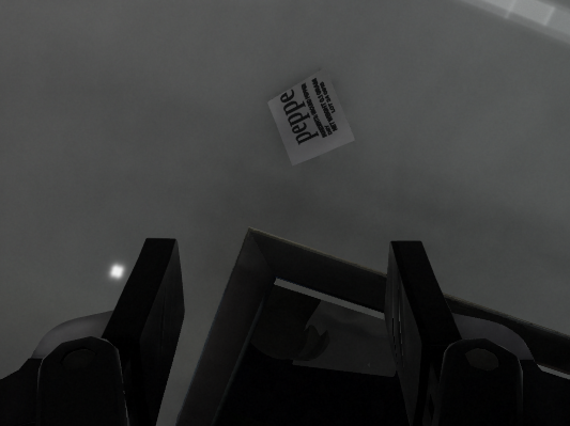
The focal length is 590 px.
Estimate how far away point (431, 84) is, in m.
0.215
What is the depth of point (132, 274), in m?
0.117
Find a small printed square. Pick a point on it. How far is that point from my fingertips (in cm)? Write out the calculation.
Where the fingertips would meet: at (286, 268), depth: about 13.9 cm
Small printed square: at (312, 117), depth: about 21.7 cm
Ahead = object depth - fingertip depth = 21.7 - 13.9 = 7.8 cm
Right of the fingertips: about 0.8 cm
Down from the fingertips: about -4.8 cm
Distance = sqrt(ahead^2 + right^2 + down^2) = sqrt(7.8^2 + 0.8^2 + (-4.8)^2) = 9.2 cm
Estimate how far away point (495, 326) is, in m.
0.108
